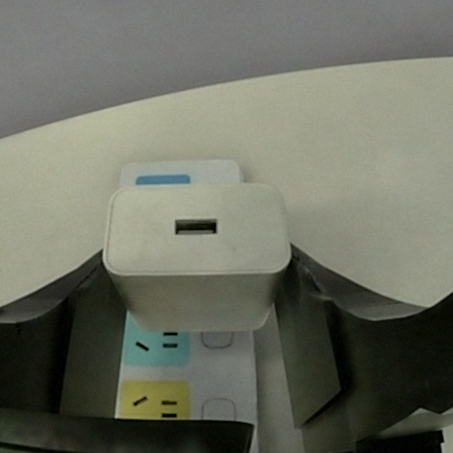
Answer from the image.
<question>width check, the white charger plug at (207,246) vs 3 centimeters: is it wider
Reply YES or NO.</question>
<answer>YES</answer>
